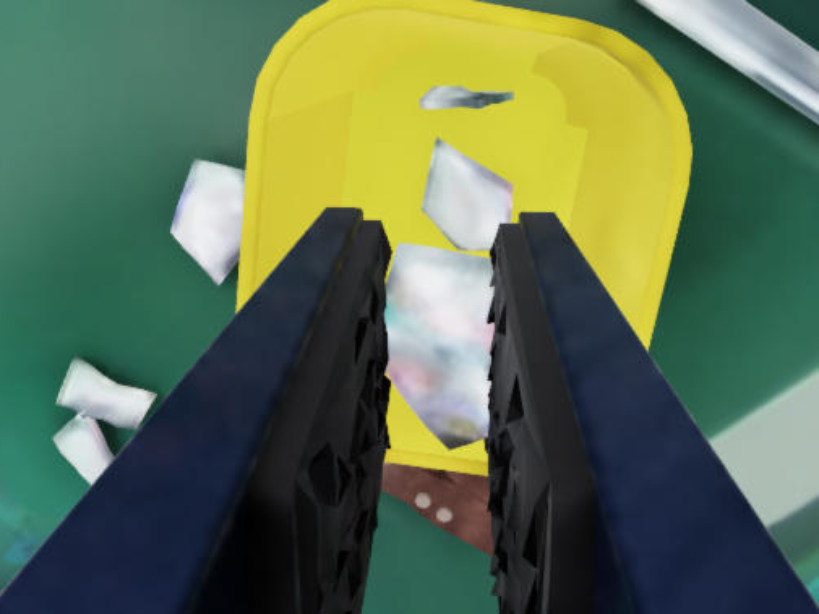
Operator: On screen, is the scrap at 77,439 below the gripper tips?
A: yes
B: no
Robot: A
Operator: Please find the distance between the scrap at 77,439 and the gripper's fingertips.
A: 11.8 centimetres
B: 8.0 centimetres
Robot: A
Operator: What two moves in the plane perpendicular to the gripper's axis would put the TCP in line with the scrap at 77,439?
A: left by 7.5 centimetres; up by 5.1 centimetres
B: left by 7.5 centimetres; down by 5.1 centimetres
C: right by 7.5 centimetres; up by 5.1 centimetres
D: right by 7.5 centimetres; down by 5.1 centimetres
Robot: B
